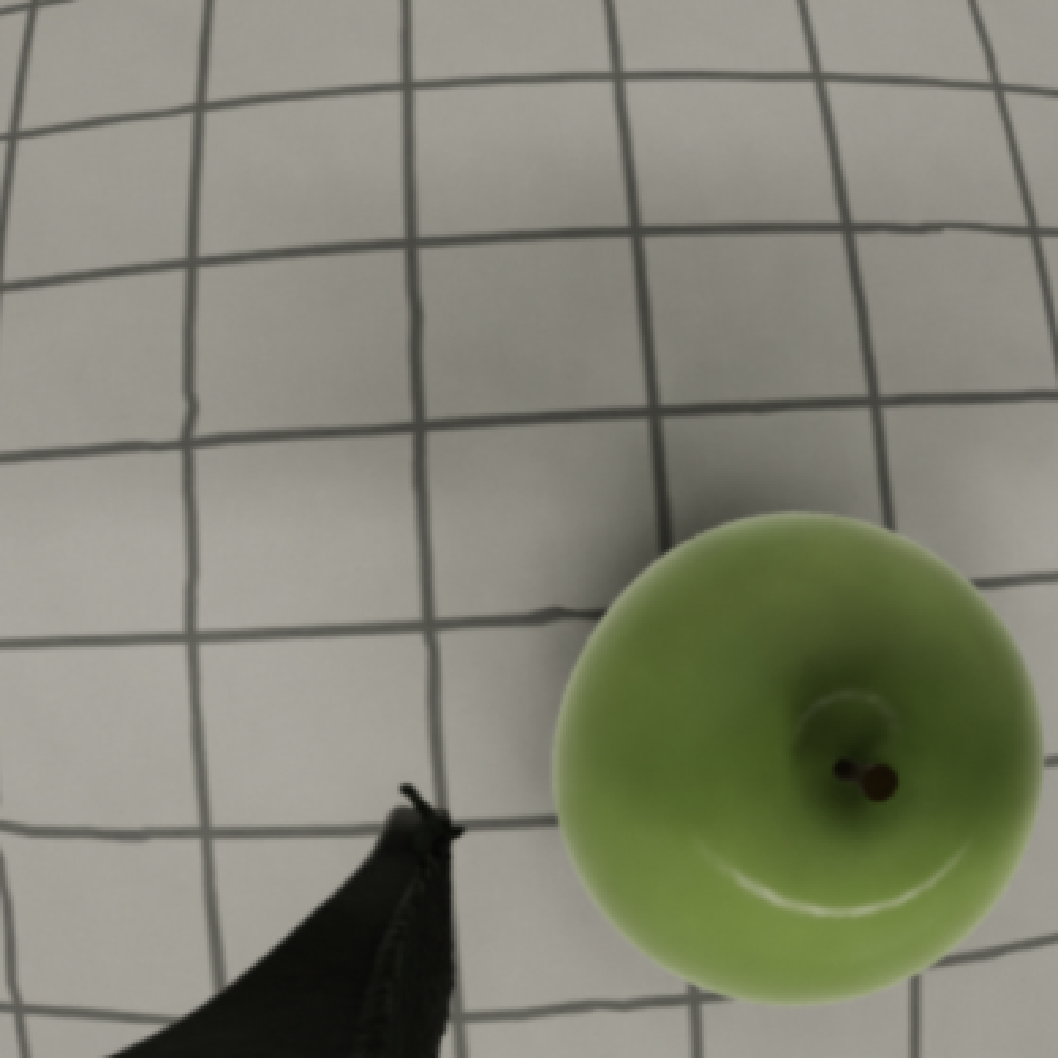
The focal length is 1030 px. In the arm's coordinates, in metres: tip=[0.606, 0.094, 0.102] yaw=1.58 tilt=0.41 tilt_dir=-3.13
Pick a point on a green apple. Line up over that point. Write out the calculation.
Green apple: at (735, 798)
Spot straight below the gripper: (847, 846)
Gap right in the picture ≈ -0.015 m
Gap up in the picture ≈ 0.006 m
Picture right, in the arm's axes = (cos(yaw), sin(yaw)) = (cos(1.58), sin(1.58)) = (-0.009, 1.000)
Picture up, in the arm's axes = (-sin(yaw), cos(yaw)) = (-1.000, -0.009)
Move = gap right · picture right + gap up · picture up = -0.015 · (-0.009, 1.000) + 0.006 · (-1.000, -0.009) = (-0.006, -0.015) m
New position = tip + move = (0.606, 0.094) + (-0.006, -0.015) = (0.600, 0.079) m
Length of the move = √((-0.006)² + (-0.015)²) = 0.016 m
Lined up already (within 0.02 m)? 0.016 < 0.02, so yes
